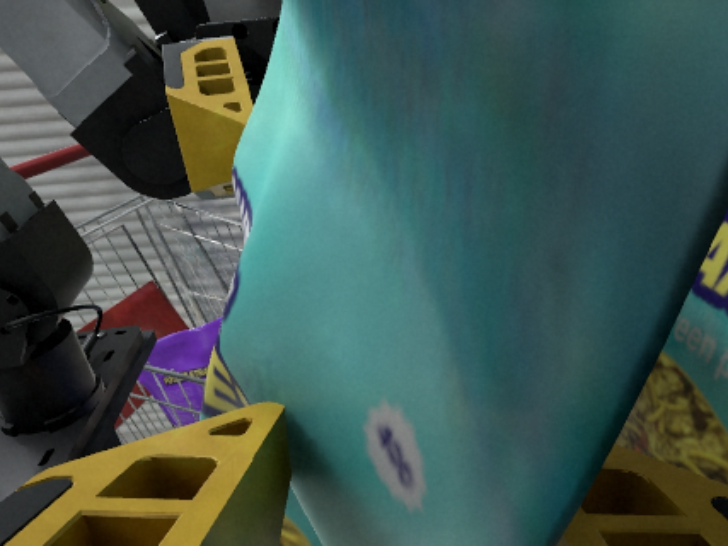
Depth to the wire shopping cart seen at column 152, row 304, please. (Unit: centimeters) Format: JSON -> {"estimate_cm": 97.7}
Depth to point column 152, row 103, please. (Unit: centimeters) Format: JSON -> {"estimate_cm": 28.4}
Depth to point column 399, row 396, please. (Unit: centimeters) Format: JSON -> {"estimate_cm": 6.4}
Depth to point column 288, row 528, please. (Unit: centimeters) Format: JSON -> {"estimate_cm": 15.5}
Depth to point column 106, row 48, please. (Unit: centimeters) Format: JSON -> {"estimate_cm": 27.0}
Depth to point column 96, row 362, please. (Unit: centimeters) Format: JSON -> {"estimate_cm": 44.5}
